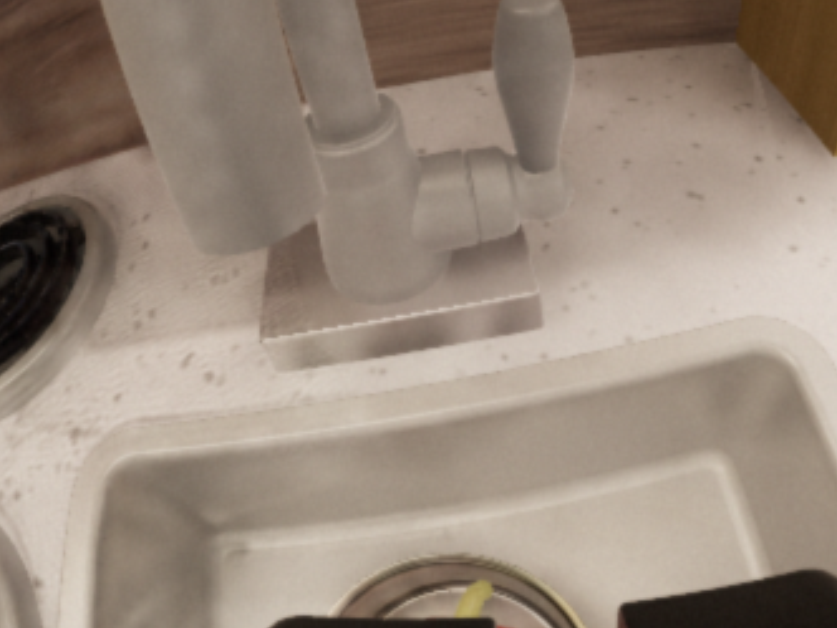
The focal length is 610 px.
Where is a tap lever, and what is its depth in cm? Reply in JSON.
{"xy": [530, 26], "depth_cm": 13.9}
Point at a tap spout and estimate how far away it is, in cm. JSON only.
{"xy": [192, 26], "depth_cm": 5.0}
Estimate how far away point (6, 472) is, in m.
0.171
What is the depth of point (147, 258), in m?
0.238
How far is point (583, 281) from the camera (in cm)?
21.1
